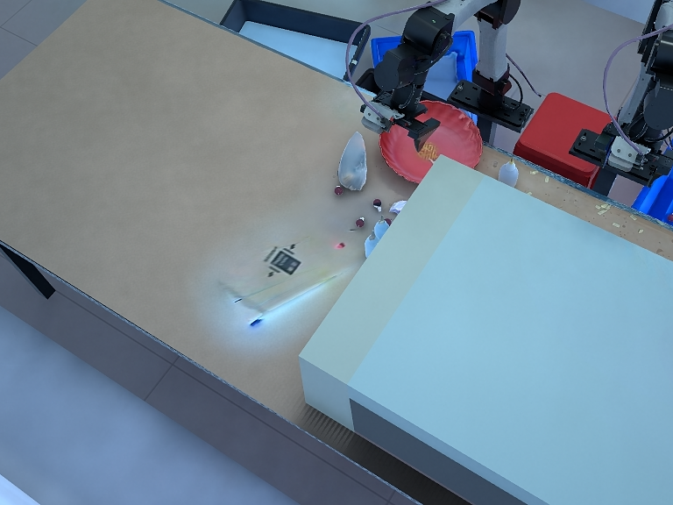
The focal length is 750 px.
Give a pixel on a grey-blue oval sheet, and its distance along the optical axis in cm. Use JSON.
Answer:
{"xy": [357, 160], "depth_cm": 177.6}

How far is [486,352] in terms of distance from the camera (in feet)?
4.227

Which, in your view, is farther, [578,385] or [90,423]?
[90,423]

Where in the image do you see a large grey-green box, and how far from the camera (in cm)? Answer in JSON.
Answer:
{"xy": [513, 391], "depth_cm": 125.0}

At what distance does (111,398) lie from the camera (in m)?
2.353

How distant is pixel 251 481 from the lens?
7.203 feet

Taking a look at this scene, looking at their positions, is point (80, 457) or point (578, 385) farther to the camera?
point (80, 457)

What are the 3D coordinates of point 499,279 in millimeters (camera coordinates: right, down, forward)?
(296, 49, 1356)

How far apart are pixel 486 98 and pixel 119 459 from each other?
1.485 metres

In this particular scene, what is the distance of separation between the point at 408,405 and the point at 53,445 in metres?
1.465

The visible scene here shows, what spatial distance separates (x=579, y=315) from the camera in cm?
131.1

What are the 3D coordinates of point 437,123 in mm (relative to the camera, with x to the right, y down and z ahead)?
(207, -264, 1526)

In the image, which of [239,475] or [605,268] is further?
[239,475]

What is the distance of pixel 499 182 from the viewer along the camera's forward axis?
1461 mm

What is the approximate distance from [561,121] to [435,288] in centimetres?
105.9

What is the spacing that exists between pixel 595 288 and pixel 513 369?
0.729ft

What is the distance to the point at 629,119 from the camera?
1.637m

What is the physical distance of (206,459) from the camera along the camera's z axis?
2237mm

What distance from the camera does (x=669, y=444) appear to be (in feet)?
3.902
